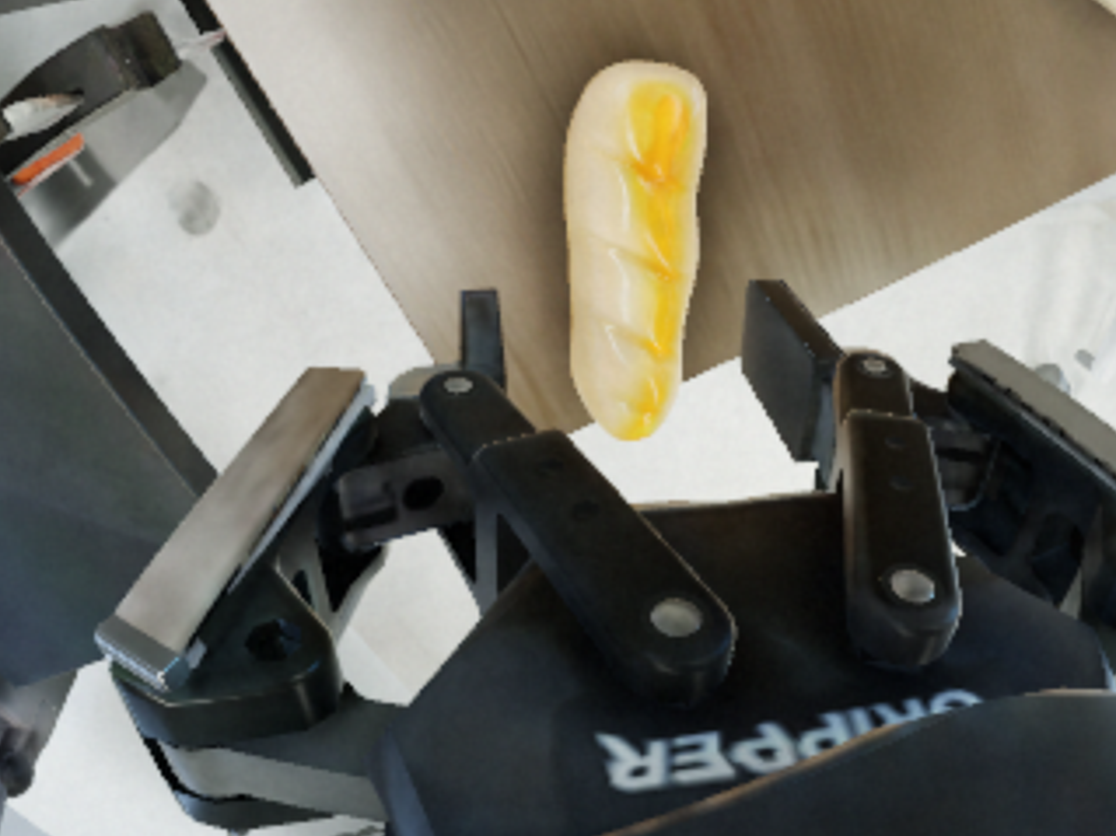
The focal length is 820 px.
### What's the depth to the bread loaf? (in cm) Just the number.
19.1

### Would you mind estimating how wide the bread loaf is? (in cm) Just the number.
3.2

